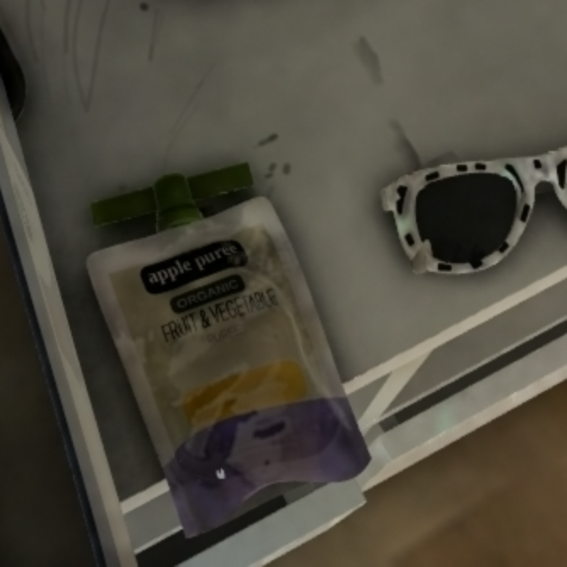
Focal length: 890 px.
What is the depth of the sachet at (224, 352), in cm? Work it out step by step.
Actual size ≈ 12.9 cm
Edges: (159, 177), (277, 495)
Size in the image = √((277 − 159)² + (495 − 177)²) = 339 px
Depth = focal length × actual size / size in the image = 890 × 12.9 / 339 = 33.9 cm
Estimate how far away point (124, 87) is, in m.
0.383
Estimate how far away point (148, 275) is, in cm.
33.7
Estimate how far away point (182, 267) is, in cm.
33.9
